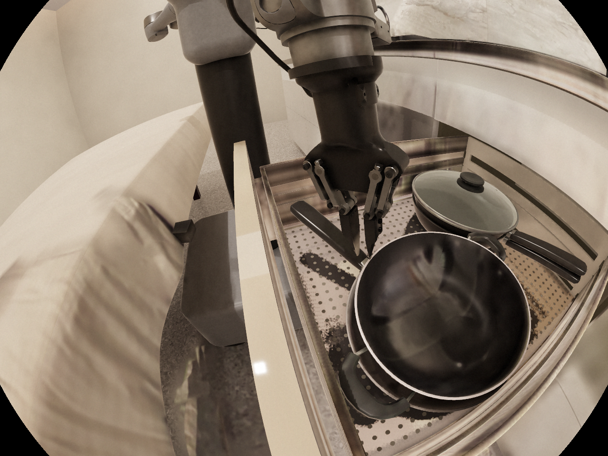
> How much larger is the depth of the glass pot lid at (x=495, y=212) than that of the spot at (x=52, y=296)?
151 millimetres.
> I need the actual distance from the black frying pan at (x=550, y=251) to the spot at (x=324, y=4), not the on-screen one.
419 millimetres.
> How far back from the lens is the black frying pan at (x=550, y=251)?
217 millimetres.
